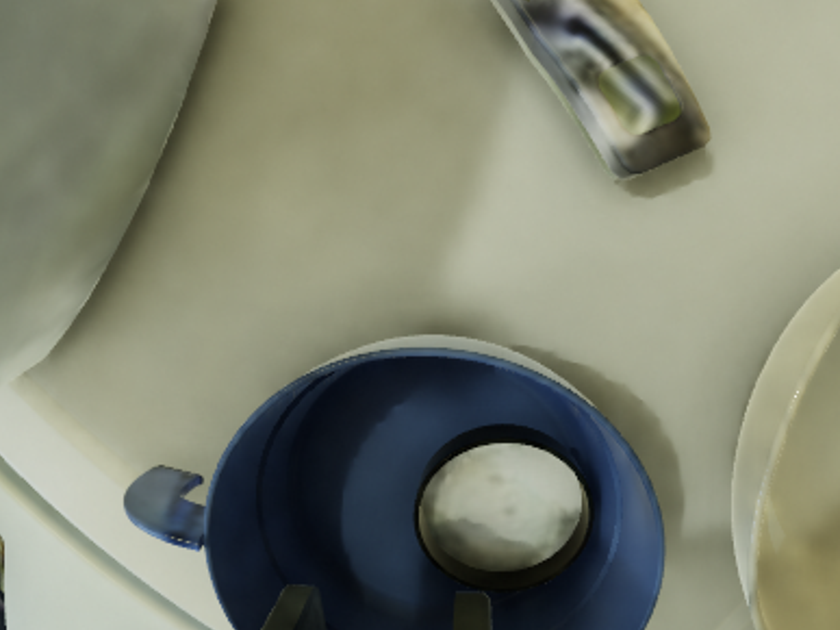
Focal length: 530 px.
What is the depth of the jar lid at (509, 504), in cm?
15.1
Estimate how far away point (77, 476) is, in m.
0.157
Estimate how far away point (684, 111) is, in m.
0.114
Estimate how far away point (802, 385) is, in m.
0.096
